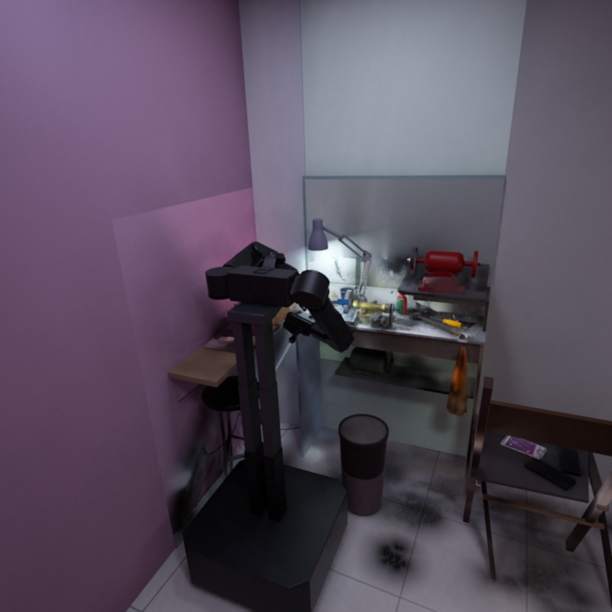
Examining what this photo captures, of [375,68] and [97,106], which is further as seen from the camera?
[375,68]

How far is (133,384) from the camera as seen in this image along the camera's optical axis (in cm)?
172.7

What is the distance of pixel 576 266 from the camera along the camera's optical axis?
205.9 centimetres

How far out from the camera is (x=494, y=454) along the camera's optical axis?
1892 millimetres

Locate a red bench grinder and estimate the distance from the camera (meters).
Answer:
(441, 278), 2.124 meters

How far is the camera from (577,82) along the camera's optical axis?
1.823 meters

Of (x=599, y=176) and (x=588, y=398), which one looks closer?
(x=599, y=176)

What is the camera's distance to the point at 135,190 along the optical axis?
1.630 metres

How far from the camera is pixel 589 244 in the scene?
200.8 cm

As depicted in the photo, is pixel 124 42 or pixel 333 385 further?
pixel 333 385

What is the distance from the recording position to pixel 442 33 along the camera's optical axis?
76.35 inches

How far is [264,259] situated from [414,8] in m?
1.337

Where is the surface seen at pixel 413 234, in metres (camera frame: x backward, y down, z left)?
(-2.278, -0.373, -0.567)

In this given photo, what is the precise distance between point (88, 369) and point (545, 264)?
205.8 centimetres

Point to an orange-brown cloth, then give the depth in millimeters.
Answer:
(455, 407), 2184 millimeters

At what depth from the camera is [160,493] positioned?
77.19 inches

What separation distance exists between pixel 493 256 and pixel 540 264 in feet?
0.722

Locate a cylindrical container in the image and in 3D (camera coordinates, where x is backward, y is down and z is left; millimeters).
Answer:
[356,447], at (-2076, 679, -244)

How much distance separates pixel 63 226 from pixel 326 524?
62.33 inches

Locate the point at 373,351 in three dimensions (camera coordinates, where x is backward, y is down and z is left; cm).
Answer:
(-242.7, 25.6, -37.9)

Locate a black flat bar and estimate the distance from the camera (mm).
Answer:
(564,485), 1704 mm
